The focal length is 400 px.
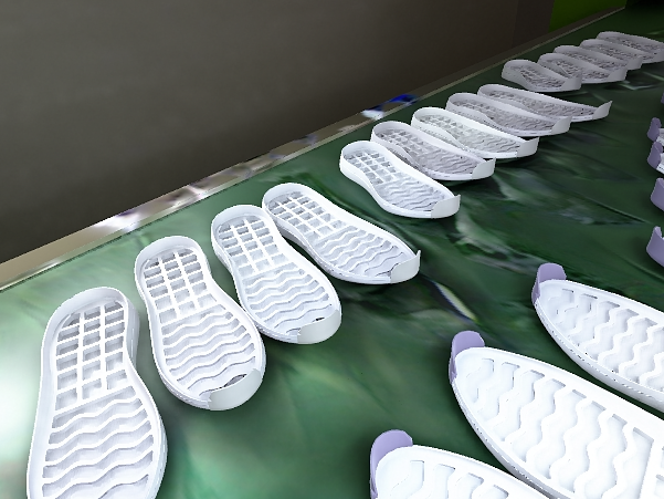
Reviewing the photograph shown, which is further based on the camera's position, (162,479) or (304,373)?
(304,373)

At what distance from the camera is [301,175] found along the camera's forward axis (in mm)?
589

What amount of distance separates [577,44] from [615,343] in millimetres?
1163

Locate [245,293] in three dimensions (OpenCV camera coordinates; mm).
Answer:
(-80, 40, 365)

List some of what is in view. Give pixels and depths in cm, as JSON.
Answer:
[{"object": "sole", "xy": [317, 227], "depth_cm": 44.1}]

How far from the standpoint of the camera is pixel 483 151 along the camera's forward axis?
1.860ft

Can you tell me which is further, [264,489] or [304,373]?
[304,373]

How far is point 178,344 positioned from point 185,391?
0.051 m

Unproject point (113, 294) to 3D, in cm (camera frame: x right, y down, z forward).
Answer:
(-20.3, 4.2, 36.0)

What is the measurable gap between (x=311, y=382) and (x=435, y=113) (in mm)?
568

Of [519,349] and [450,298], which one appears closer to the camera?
[519,349]

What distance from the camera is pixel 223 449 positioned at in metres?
0.256

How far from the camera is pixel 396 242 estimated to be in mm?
410

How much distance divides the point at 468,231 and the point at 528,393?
202mm

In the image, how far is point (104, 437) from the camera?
0.261 m

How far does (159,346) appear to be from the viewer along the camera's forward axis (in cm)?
31.8

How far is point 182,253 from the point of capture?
0.423m

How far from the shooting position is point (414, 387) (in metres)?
0.285
